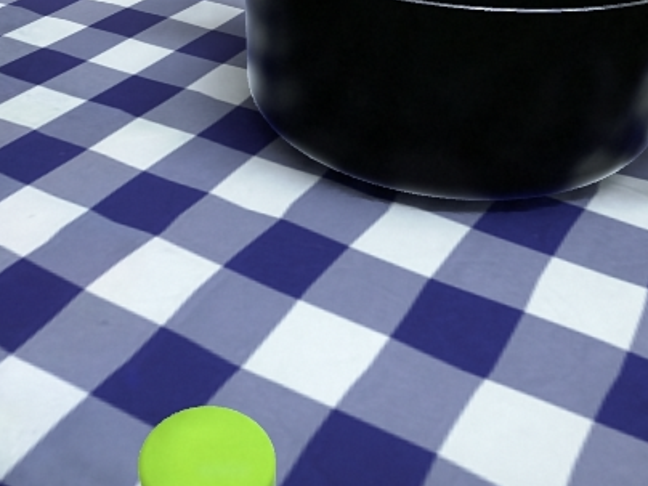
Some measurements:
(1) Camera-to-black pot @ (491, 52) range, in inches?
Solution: From the lens, the black pot @ (491, 52) is about 12.6 inches away.
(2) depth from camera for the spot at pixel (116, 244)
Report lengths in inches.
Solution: The spot at pixel (116, 244) sits 13.5 inches from the camera.
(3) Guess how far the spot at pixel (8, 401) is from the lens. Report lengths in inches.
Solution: The z-distance from the camera to the spot at pixel (8, 401) is 10.7 inches.
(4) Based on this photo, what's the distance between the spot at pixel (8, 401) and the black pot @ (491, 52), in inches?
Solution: Measured in 3D, the distance from the spot at pixel (8, 401) to the black pot @ (491, 52) is 9.3 inches.
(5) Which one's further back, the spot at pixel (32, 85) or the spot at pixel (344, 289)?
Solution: Between the spot at pixel (344, 289) and the spot at pixel (32, 85), the one that lies farther from the camera is the spot at pixel (32, 85).
